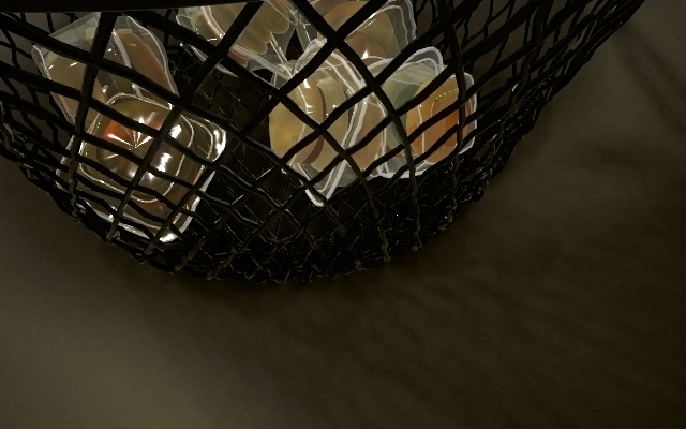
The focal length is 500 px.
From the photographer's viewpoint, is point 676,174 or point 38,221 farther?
point 676,174

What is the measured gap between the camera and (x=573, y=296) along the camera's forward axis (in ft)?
0.478

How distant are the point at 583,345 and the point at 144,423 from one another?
0.117m

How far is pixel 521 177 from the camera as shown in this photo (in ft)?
0.559

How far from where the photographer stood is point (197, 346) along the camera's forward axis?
0.431ft

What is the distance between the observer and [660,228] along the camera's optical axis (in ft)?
0.529

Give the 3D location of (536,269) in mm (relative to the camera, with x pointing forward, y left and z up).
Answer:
(150, -59, -17)

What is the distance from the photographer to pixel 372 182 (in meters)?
0.166

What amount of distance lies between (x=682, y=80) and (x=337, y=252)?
174 millimetres

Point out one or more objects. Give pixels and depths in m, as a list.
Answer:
- black basket (134,8): 0.037 m

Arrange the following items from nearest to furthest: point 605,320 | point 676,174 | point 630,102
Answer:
point 605,320
point 676,174
point 630,102

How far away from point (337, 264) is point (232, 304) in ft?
0.106

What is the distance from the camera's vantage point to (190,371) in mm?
128

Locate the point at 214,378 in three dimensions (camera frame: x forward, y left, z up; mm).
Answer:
(127, 33, -42)

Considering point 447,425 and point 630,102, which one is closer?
point 447,425

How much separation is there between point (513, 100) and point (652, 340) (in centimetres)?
9.8

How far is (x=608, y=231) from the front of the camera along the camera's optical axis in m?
0.160

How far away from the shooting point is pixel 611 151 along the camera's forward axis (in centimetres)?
18.0
